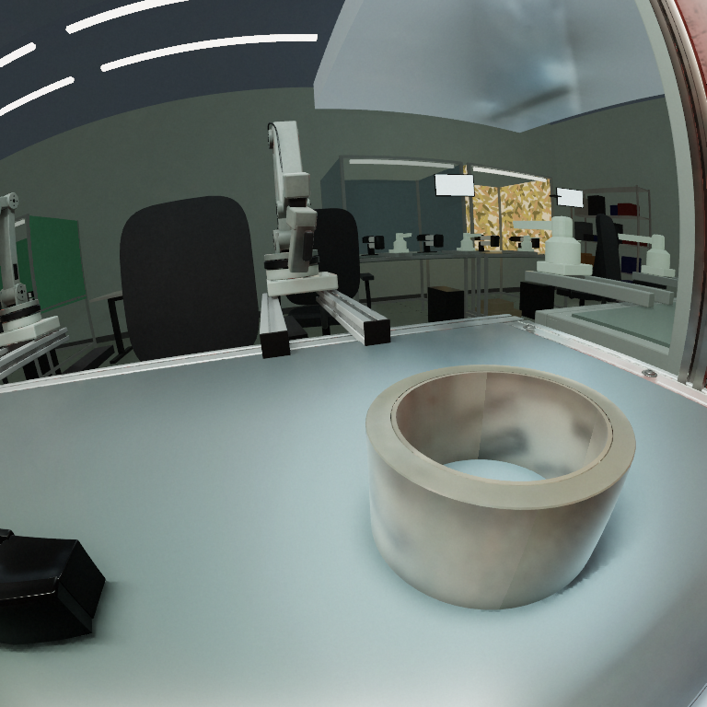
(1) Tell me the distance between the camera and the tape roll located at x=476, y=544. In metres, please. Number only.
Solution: 0.078
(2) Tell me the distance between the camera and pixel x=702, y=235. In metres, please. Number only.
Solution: 0.174
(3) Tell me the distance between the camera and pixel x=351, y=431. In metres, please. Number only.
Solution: 0.207
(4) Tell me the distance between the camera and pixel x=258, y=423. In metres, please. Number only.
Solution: 0.223
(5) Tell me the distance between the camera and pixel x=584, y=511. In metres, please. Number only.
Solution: 0.069
